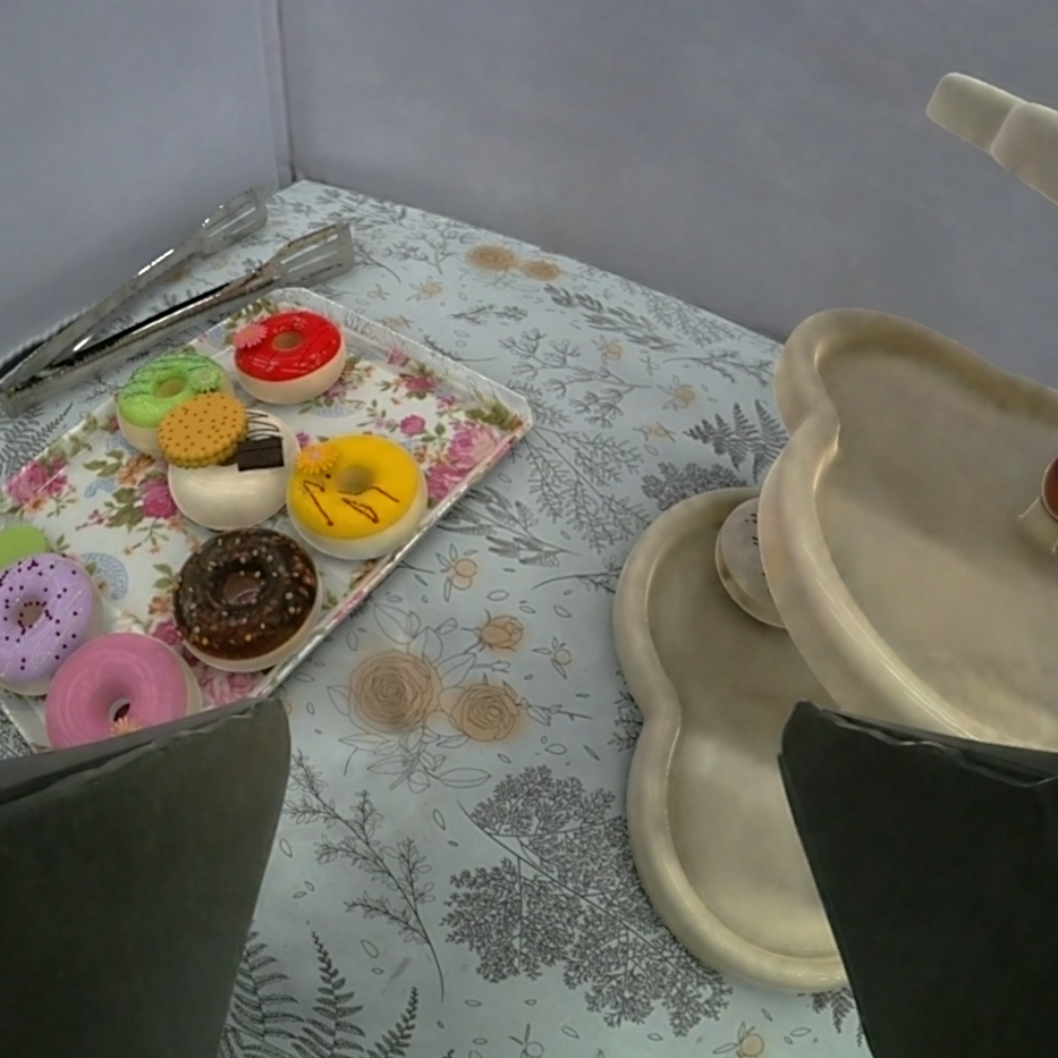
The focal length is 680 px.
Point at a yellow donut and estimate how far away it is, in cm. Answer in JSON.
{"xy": [318, 492], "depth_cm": 30.2}
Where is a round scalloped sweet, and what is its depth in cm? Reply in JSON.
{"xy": [212, 426], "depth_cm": 31.2}
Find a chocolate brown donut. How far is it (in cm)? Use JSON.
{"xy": [212, 578], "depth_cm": 27.4}
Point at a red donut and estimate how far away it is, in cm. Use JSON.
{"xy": [284, 355], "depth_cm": 36.0}
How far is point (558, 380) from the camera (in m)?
0.41
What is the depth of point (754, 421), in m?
0.41
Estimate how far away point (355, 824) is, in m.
0.25
